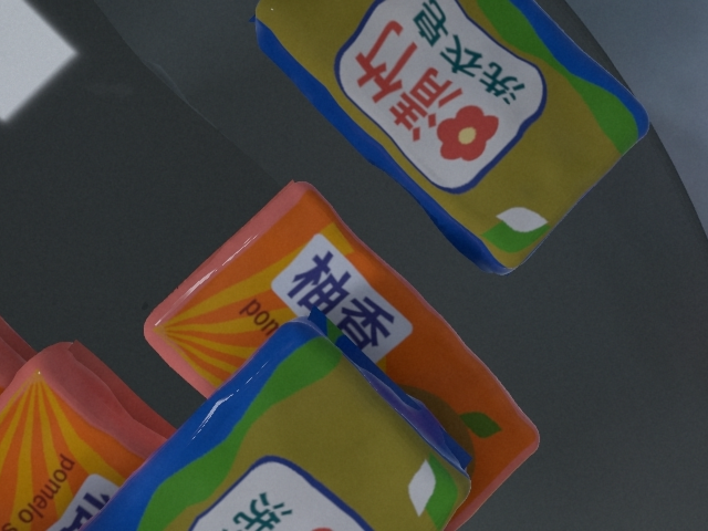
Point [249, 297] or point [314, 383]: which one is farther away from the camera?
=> Point [249, 297]
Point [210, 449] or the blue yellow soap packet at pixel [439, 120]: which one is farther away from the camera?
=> The blue yellow soap packet at pixel [439, 120]
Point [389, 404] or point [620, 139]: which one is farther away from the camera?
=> Point [620, 139]
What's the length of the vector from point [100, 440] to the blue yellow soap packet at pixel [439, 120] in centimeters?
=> Approx. 13.3 centimetres
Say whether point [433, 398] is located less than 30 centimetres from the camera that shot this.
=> Yes
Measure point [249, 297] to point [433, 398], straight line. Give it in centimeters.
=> Approx. 6.1 centimetres
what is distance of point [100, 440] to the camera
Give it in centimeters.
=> Approx. 22.3 centimetres
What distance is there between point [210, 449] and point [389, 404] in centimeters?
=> Approx. 4.6 centimetres
